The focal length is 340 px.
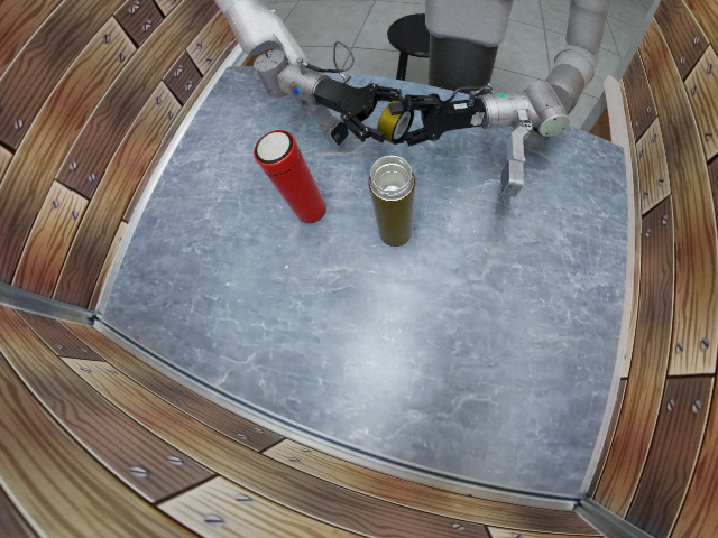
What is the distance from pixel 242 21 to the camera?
1.584 feet

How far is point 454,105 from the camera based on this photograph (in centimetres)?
46.6

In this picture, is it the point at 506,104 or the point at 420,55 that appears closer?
the point at 506,104

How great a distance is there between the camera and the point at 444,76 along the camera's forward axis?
2.398 ft

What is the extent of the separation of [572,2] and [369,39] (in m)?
1.64

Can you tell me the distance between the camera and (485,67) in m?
0.68

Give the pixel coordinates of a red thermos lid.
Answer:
[277,151]

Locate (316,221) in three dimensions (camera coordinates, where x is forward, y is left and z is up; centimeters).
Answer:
(67.3, 8.4, 9.5)

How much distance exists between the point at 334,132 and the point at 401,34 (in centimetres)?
90.8

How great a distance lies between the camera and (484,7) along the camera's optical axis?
1.642 feet

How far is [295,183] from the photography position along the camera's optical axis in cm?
52.4

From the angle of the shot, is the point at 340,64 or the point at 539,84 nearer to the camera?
the point at 539,84

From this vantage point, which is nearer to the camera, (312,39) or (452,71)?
(452,71)

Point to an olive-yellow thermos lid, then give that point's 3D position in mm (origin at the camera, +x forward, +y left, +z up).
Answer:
(398, 123), at (474, -59, 215)

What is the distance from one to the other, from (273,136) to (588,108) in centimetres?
189.5

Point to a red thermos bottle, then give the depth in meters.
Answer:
(304,194), 0.566 meters

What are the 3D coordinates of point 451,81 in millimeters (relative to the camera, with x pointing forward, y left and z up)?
(732, -227, 461)

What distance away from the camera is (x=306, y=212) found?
624 millimetres

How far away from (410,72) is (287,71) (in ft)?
4.69

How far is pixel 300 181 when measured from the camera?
0.53 m
